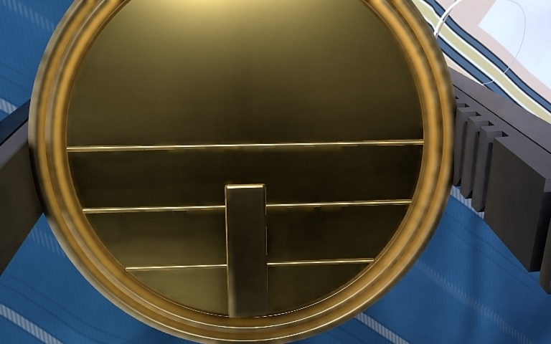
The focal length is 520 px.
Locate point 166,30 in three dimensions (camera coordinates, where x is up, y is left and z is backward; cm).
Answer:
(2.0, 1.6, -7.5)

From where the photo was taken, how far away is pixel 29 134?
0.245 feet

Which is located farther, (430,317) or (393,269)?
(430,317)

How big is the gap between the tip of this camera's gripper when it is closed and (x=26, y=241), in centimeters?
13.9

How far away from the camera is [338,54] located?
0.253ft

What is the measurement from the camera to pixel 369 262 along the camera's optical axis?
82 mm

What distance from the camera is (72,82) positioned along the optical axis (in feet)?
0.250

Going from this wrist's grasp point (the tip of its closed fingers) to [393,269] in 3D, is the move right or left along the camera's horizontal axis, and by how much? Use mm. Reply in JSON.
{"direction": "right", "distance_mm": 24}

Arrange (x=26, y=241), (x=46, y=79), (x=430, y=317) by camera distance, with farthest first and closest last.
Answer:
(x=430, y=317) > (x=26, y=241) > (x=46, y=79)

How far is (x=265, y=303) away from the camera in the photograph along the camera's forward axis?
0.081 meters

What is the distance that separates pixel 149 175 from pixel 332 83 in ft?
0.101

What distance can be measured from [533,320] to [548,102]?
0.100 metres

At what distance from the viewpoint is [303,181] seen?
8.0cm

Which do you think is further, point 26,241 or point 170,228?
point 26,241

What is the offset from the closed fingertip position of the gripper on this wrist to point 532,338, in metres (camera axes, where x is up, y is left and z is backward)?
(-0.088, -0.125, -0.145)

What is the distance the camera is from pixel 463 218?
22.6cm

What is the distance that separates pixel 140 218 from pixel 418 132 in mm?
44

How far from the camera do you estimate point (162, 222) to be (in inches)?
3.13

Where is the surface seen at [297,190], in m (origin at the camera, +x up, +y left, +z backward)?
(-0.003, -0.003, -0.080)

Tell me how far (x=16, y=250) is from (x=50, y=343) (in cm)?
15.6

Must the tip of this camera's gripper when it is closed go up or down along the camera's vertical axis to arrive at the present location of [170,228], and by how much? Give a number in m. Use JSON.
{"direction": "down", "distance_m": 0.019}

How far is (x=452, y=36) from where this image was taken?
21.3 centimetres

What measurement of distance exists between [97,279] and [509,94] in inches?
7.76

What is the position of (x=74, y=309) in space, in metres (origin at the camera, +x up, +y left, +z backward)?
(-0.054, 0.079, -0.204)

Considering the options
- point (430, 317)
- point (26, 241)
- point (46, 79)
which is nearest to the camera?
point (46, 79)

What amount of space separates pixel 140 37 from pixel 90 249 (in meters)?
0.032
